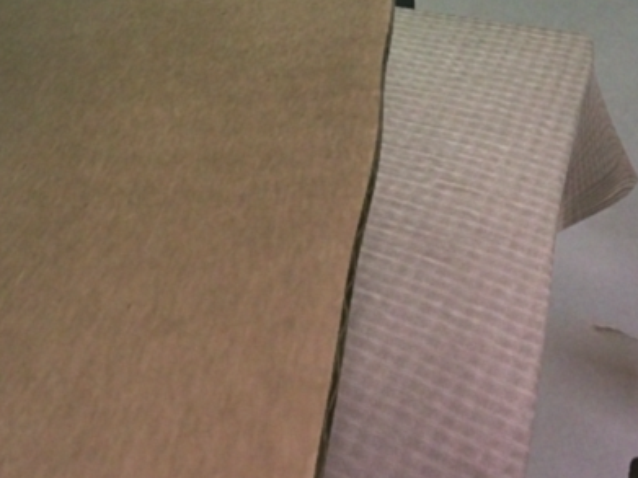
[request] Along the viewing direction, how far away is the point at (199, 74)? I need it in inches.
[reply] ~3.4 inches
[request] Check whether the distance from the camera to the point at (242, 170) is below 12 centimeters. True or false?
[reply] true
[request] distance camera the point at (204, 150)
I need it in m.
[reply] ~0.075 meters
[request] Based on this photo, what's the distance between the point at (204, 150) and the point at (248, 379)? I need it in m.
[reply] ~0.041 meters
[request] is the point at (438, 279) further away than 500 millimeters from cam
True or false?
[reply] false
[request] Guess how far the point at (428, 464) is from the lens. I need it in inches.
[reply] ~7.8 inches
